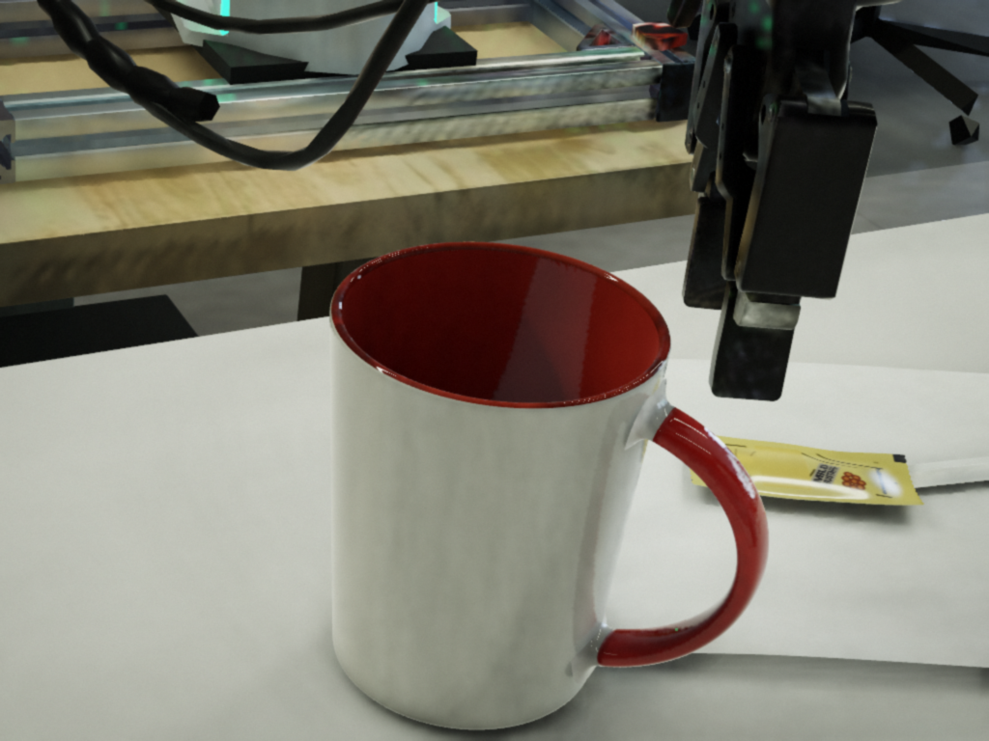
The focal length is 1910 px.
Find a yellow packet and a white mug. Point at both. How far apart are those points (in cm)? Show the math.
Yellow packet: pixel (822, 482), depth ≈ 64.4 cm
White mug: pixel (461, 389), depth ≈ 55.4 cm
Offset across the image ≈ 12.5 cm
Depth offset = 64.4 - 55.4 = 9.0 cm
Total distance = sqrt(offset across the image^2 + depth offset^2) = sqrt(12.5^2 + 9.0^2) = 15.4 cm
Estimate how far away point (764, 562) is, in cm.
49.6
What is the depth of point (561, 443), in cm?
47.0
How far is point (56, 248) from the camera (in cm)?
105.8
